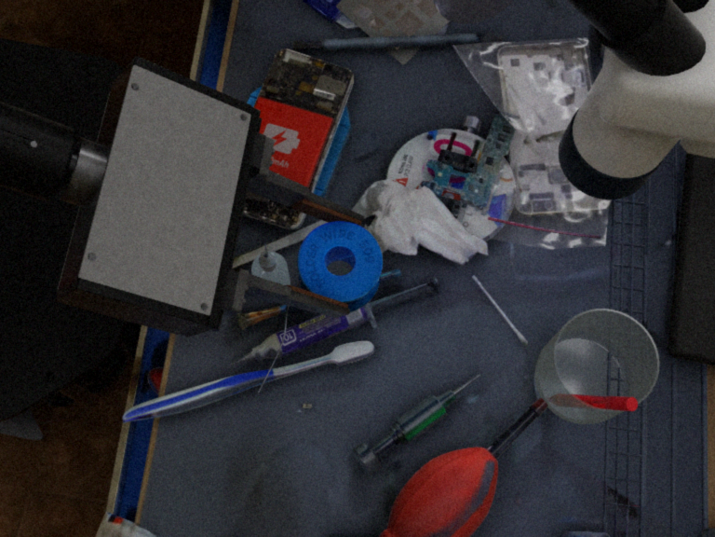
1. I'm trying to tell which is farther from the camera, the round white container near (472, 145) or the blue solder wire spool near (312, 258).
the round white container
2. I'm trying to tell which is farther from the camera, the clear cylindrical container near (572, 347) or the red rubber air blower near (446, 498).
the clear cylindrical container
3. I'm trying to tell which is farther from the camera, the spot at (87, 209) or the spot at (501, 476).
the spot at (501, 476)
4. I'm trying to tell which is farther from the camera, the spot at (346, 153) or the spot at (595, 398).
the spot at (346, 153)
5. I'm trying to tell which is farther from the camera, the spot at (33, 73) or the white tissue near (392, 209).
the spot at (33, 73)
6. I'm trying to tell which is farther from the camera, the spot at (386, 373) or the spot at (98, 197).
the spot at (386, 373)
